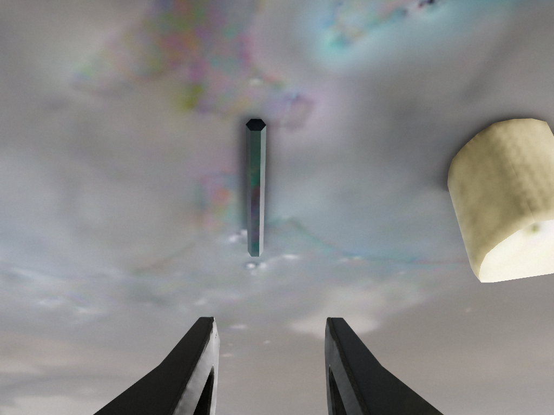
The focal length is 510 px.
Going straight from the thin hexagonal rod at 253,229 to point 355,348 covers 122 mm.
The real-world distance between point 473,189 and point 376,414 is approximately 126 mm.
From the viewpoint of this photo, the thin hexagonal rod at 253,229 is 242 mm away.
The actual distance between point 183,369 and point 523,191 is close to 131 mm.
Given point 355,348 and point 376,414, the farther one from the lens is point 355,348.
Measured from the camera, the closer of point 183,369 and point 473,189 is point 183,369.
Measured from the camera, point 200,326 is 142 mm away.
